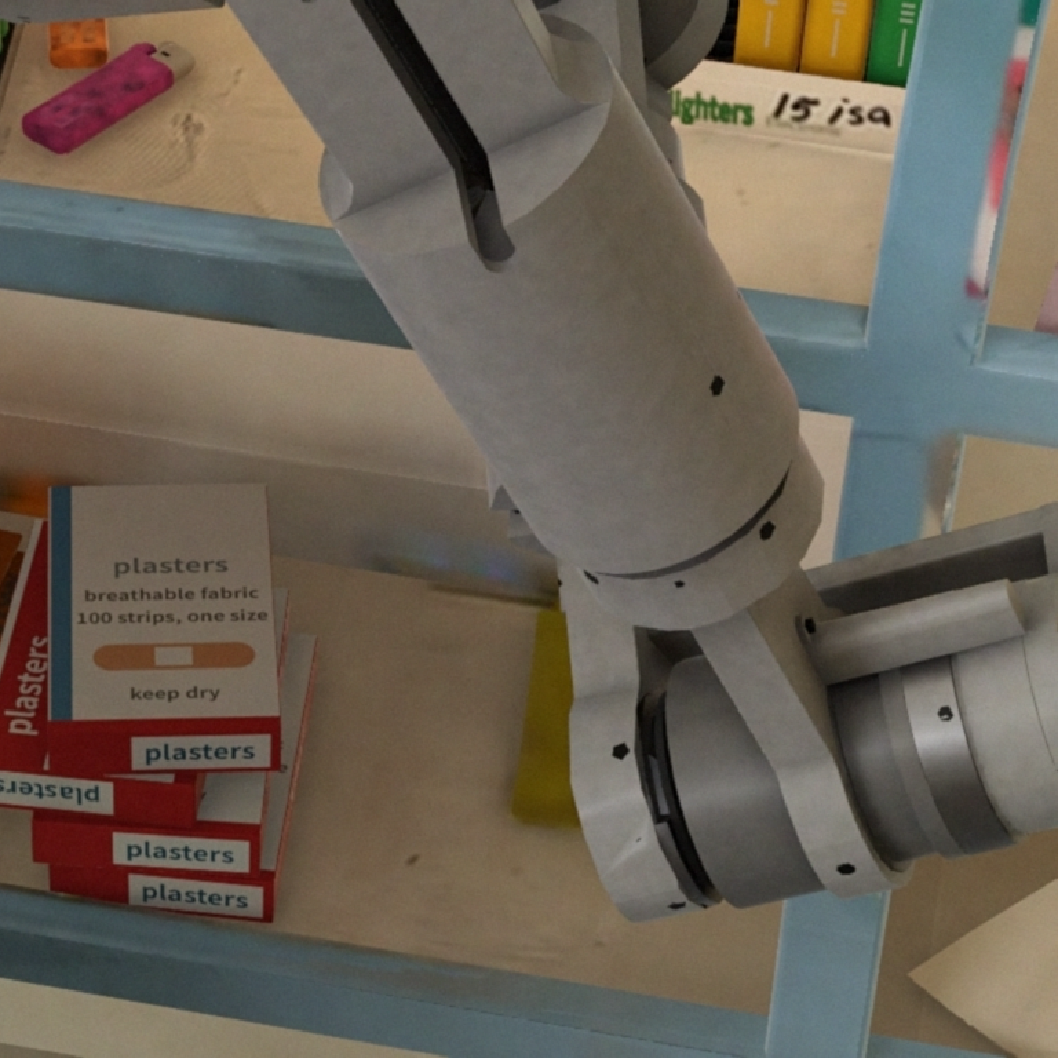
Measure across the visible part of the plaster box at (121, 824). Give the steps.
Physical span ≈ 10.1 cm
Edge pixels: (32, 824), (265, 824)
Apparent span = 265 − 32 = 233 px
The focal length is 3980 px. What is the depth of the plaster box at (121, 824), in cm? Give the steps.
Distance = focal length × physical span / apparent span = 3980 × 10.1 / 233 = 172.5 cm
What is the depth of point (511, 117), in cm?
88.9
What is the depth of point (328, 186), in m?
0.913
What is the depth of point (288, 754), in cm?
178.6
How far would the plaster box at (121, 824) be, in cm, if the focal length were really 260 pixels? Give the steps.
Distance = focal length × physical span / apparent span = 260 × 10.1 / 233 = 11.3 cm
